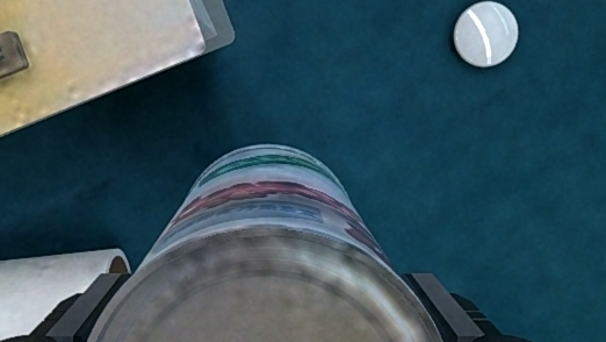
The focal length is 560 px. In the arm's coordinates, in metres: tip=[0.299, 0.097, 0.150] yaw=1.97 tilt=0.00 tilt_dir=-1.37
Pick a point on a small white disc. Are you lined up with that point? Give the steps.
Small white disc: at (485, 36)
Going straight down, the gripper lands at: (267, 235)
Gap right in the picture: about 0.100 m
Gap up in the picture: about 0.076 m
Picture right, in the arm's axes = (cos(yaw), sin(yaw)) = (cos(1.97), sin(1.97)) = (-0.389, 0.921)
Picture up, in the arm's axes = (-sin(yaw), cos(yaw)) = (-0.921, -0.389)
Move = gap right * picture right + gap up * picture up = 0.100 * (-0.389, 0.921) + 0.076 * (-0.921, -0.389) = (-0.109, 0.063) m
Target = tip + move = (0.299, 0.097) + (-0.109, 0.063) = (0.190, 0.160) m
Distance to move = sqrt((-0.109)^2 + 0.063^2) = 0.126 m
Lined up (within 0.02 m)? 0.126 >= 0.02, so no
